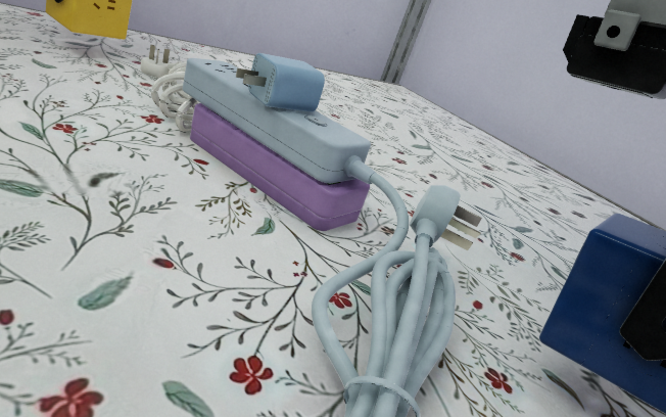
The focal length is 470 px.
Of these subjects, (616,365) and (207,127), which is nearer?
(616,365)

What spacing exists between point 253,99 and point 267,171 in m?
0.051

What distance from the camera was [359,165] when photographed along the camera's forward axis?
0.299m

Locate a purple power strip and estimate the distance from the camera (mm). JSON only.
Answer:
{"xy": [311, 207], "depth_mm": 306}

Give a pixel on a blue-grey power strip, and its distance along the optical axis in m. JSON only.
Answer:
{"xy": [325, 151], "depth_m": 0.292}

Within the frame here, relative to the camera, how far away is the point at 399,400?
0.574ft

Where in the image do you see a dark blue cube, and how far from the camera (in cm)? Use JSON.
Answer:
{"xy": [587, 288], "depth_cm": 20.0}

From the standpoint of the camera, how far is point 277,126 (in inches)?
12.41

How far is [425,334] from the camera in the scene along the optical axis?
208 millimetres

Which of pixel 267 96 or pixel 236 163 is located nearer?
pixel 267 96

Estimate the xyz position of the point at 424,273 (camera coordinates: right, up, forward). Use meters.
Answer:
(0.043, -0.031, 0.222)

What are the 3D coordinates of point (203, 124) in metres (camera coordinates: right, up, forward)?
(-0.101, 0.066, 0.362)

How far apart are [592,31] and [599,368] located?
14.3 cm

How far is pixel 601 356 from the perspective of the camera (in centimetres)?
20.0

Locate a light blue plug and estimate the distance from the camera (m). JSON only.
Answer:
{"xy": [287, 80], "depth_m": 0.307}

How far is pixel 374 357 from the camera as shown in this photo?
178 millimetres

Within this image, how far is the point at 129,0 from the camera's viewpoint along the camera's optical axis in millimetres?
484

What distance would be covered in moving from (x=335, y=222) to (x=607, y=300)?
16.5 centimetres

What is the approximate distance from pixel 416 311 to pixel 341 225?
13.1 centimetres

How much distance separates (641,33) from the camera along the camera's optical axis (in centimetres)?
18.6

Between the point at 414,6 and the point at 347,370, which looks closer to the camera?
the point at 347,370
